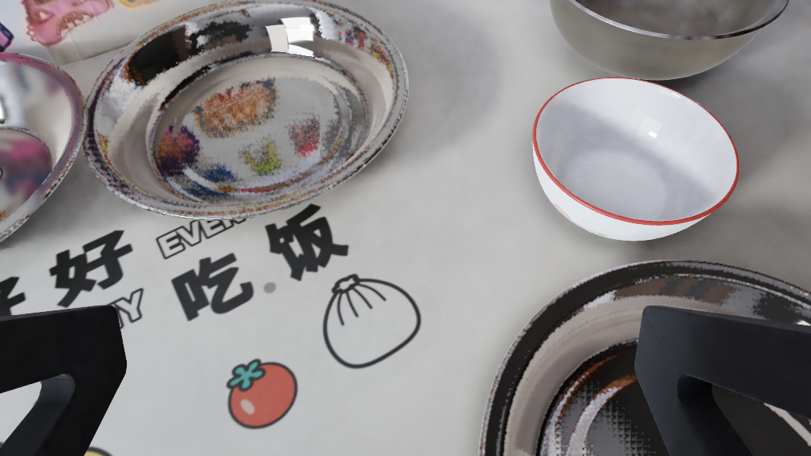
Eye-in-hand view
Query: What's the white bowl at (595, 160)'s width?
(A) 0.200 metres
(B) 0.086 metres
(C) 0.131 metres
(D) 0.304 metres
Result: B
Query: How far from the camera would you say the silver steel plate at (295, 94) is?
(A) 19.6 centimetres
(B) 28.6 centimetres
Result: B
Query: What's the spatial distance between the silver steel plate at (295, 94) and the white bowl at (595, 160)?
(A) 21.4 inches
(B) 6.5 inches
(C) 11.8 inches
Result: B
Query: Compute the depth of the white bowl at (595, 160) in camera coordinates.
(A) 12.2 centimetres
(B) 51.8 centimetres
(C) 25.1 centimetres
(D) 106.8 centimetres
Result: C
